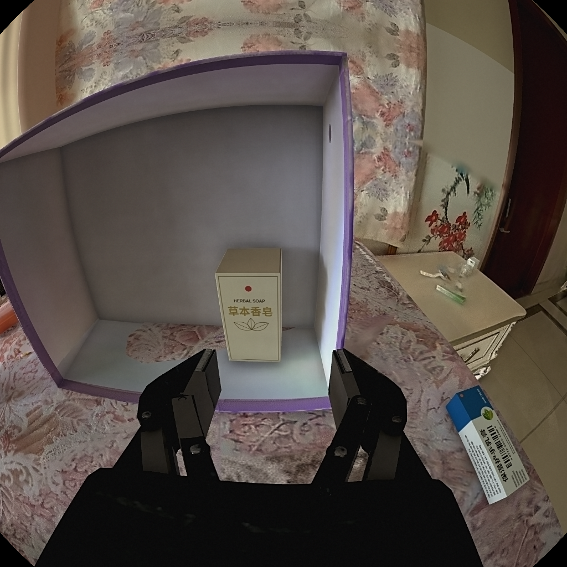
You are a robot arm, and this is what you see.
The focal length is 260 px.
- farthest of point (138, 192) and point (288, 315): Point (288, 315)
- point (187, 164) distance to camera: 21 cm
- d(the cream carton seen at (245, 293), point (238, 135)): 14 cm
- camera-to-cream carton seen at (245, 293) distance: 20 cm
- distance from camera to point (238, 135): 20 cm
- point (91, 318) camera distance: 28 cm
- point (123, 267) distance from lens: 26 cm
